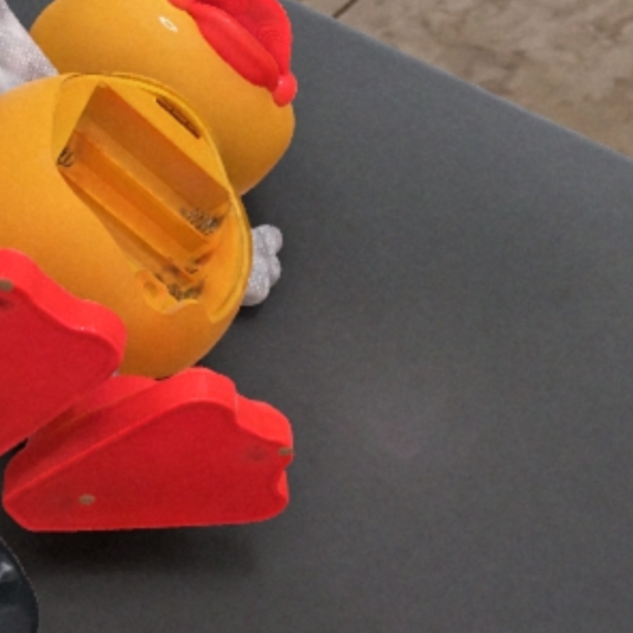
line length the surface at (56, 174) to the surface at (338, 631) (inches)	6
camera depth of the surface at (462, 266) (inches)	17
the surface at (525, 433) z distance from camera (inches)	16
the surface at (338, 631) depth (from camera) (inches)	14
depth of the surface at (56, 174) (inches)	13
